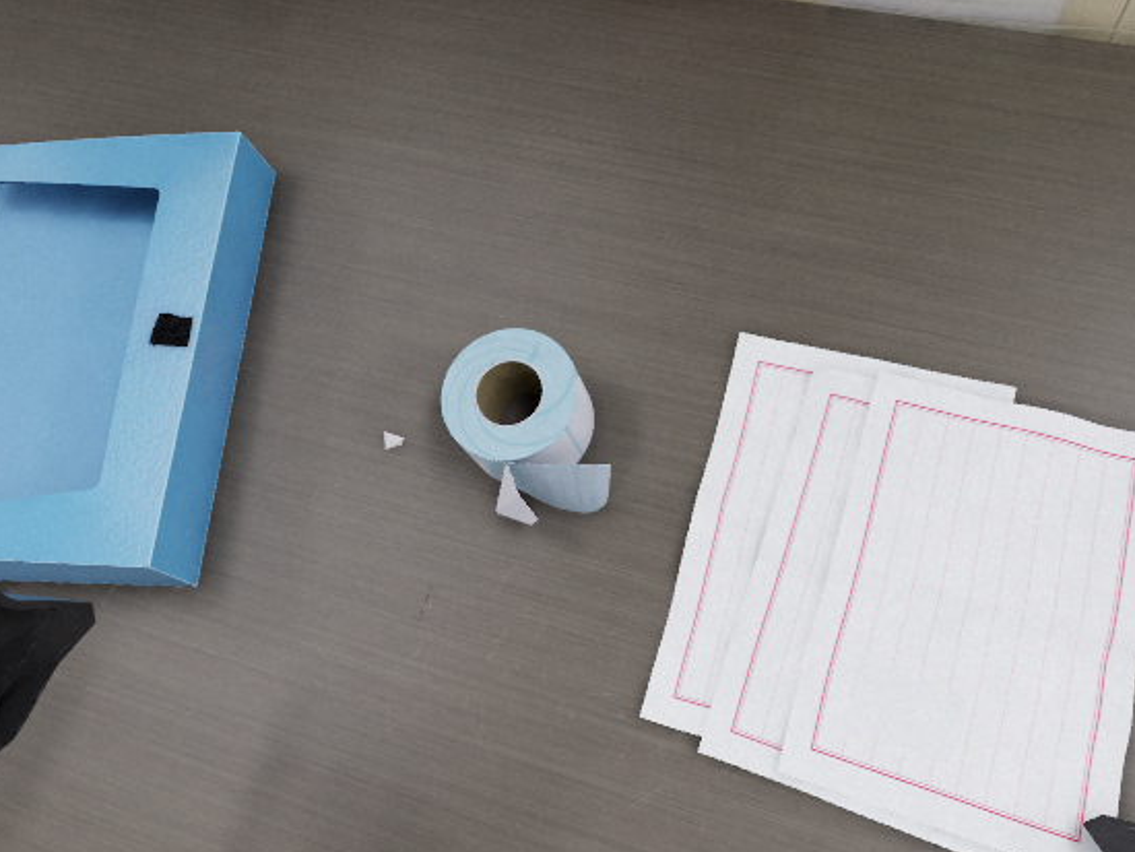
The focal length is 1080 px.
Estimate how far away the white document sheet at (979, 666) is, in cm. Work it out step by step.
True size ~ 24.9 cm
Edge pixels: (942, 829), (1039, 408)
Size in pixels = sqrt((1039 - 942)**2 + (829 - 408)**2) = 432 px
Distance from the camera = focal length * true size / size in pixels = 1080 * 24.9 / 432 = 62.2 cm
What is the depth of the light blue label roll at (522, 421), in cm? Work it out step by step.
True size ~ 12.2 cm
Edge pixels: (481, 337), (566, 509)
Size in pixels = sqrt((566 - 481)**2 + (509 - 337)**2) = 192 px
Distance from the camera = focal length * true size / size in pixels = 1080 * 12.2 / 192 = 68.6 cm
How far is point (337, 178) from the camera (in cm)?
82.6
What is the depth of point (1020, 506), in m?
0.650
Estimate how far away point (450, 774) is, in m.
0.646
